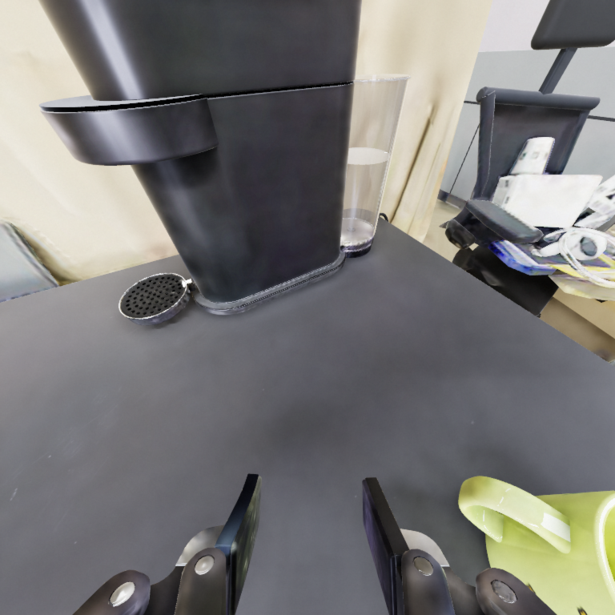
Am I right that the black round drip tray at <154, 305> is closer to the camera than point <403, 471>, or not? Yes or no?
No.
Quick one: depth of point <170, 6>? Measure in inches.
5.6in.
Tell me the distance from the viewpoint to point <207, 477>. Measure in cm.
20.2cm.
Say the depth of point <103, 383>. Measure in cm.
26.5cm.
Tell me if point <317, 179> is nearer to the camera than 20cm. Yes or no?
No.
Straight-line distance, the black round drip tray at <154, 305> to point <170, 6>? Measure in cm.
27.5cm.
